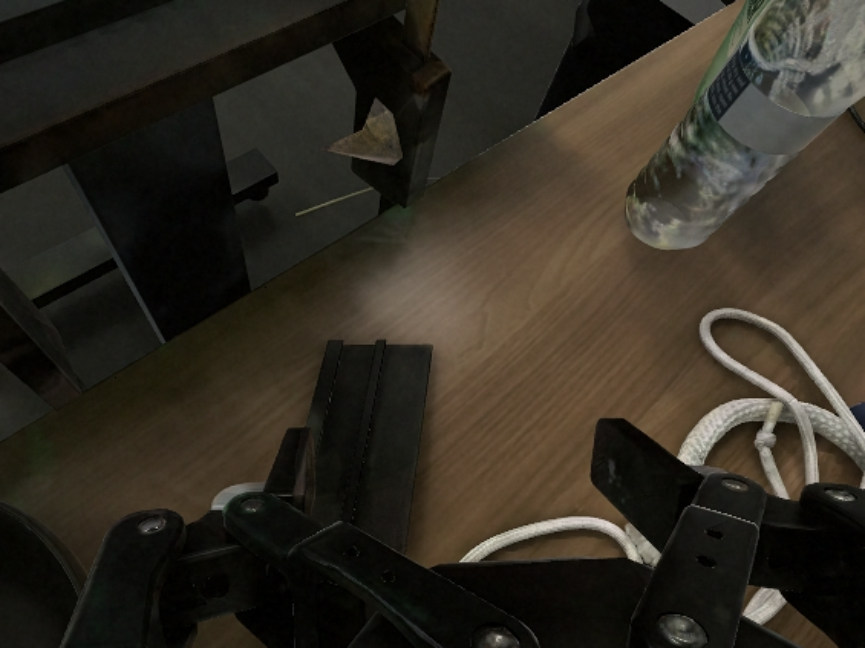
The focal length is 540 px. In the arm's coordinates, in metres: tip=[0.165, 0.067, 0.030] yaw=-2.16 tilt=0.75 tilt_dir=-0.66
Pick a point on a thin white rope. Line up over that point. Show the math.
Thin white rope: pixel (763, 443)
Going straight down, the gripper lands at: (398, 499)
Gap right in the picture: about 0.215 m
Gap up in the picture: about 0.025 m
Picture right, in the arm's axes = (cos(yaw), sin(yaw)) = (cos(-2.16), sin(-2.16)) = (-0.556, -0.831)
Picture up, in the arm's axes = (-sin(yaw), cos(yaw)) = (0.831, -0.556)
Move = gap right * picture right + gap up * picture up = 0.215 * (-0.556, -0.831) + 0.025 * (0.831, -0.556) = (-0.099, -0.193) m
Target = tip + move = (0.165, 0.067) + (-0.099, -0.193) = (0.066, -0.126) m
Length of the move = sqrt((-0.099)^2 + (-0.193)^2) = 0.217 m
Lined up before moving (within 0.02 m)? 0.217 >= 0.02, so no
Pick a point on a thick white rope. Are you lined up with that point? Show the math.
Thick white rope: pixel (712, 422)
Going straight down, the gripper lands at: (398, 499)
Gap right in the picture: about 0.186 m
Gap up in the picture: about 0.038 m
Picture right, in the arm's axes = (cos(yaw), sin(yaw)) = (cos(-2.16), sin(-2.16)) = (-0.556, -0.831)
Picture up, in the arm's axes = (-sin(yaw), cos(yaw)) = (0.831, -0.556)
Move = gap right * picture right + gap up * picture up = 0.186 * (-0.556, -0.831) + 0.038 * (0.831, -0.556) = (-0.072, -0.176) m
Target = tip + move = (0.165, 0.067) + (-0.072, -0.176) = (0.093, -0.109) m
Length of the move = sqrt((-0.072)^2 + (-0.176)^2) = 0.190 m
Lined up (within 0.02 m)? 0.190 >= 0.02, so no
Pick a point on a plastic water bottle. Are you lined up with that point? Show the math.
Plastic water bottle: pixel (727, 149)
Going straight down, the gripper lands at: (398, 499)
Gap right in the picture: about 0.189 m
Gap up in the picture: about 0.173 m
Picture right, in the arm's axes = (cos(yaw), sin(yaw)) = (cos(-2.16), sin(-2.16)) = (-0.556, -0.831)
Picture up, in the arm's axes = (-sin(yaw), cos(yaw)) = (0.831, -0.556)
Move = gap right * picture right + gap up * picture up = 0.189 * (-0.556, -0.831) + 0.173 * (0.831, -0.556) = (0.039, -0.253) m
Target = tip + move = (0.165, 0.067) + (0.039, -0.253) = (0.204, -0.186) m
Length of the move = sqrt(0.039^2 + (-0.253)^2) = 0.256 m
Lined up (within 0.02 m)? 0.256 >= 0.02, so no
